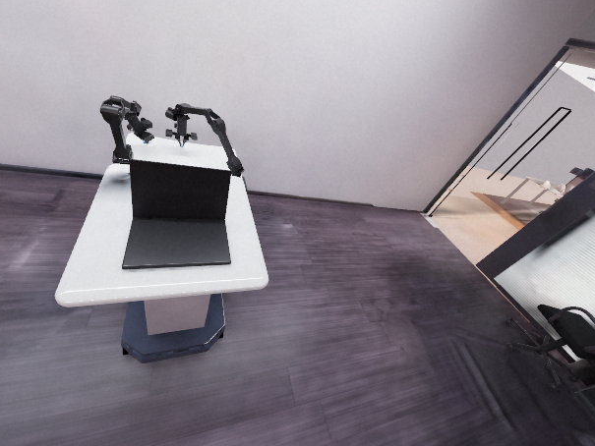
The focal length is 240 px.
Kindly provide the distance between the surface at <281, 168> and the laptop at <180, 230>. 1.67 meters
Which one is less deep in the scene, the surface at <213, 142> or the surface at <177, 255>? the surface at <177, 255>
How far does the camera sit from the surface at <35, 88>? 1.54 meters
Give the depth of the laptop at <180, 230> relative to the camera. 1.02 meters
